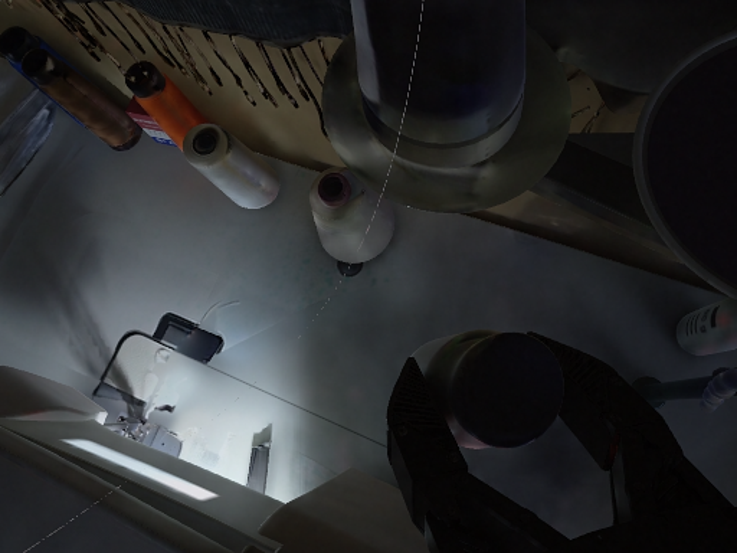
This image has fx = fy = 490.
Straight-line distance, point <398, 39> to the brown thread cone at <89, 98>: 19 in.
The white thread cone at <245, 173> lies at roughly 18 in from the camera.
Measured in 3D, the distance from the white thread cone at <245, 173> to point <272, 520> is 12 in.
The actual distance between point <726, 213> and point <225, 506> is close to 11 in.
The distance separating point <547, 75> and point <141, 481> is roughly 11 in.
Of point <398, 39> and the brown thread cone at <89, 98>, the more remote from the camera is the brown thread cone at <89, 98>.
